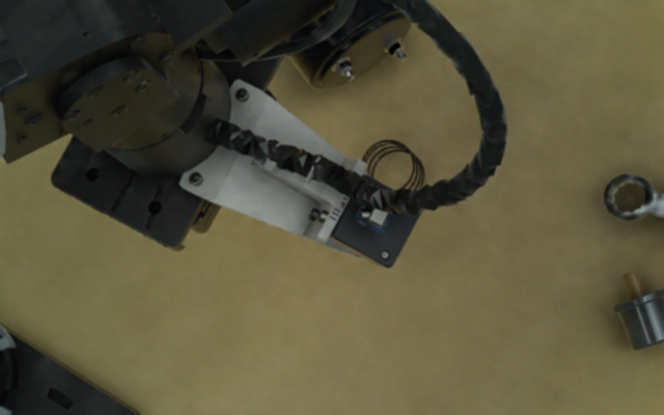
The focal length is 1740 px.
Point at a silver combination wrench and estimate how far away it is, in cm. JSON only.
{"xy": [655, 199], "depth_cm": 83.8}
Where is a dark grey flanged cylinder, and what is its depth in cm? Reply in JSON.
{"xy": [648, 321], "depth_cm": 82.1}
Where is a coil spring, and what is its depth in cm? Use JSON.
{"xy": [400, 145], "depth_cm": 85.9}
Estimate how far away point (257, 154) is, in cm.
69.9
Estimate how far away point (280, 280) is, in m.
0.886
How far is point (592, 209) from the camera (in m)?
0.857
